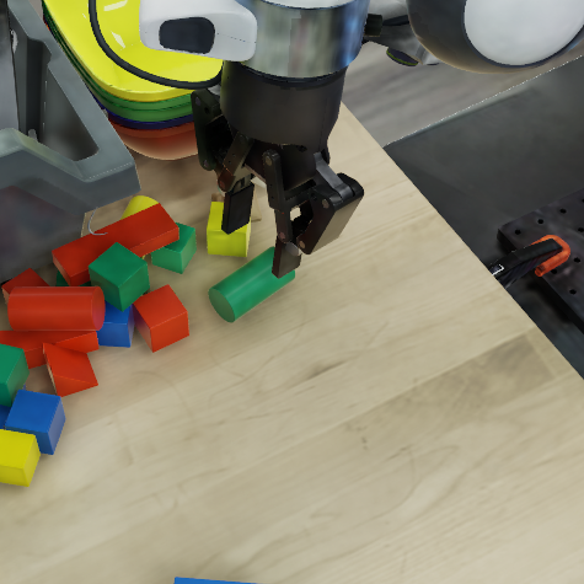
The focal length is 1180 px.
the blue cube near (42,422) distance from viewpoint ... 768 millimetres
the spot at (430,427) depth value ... 808 millimetres
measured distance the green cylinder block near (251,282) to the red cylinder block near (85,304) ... 123 millimetres
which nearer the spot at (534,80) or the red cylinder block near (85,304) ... The red cylinder block near (85,304)
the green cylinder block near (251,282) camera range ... 845 millimetres
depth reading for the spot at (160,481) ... 777 millimetres
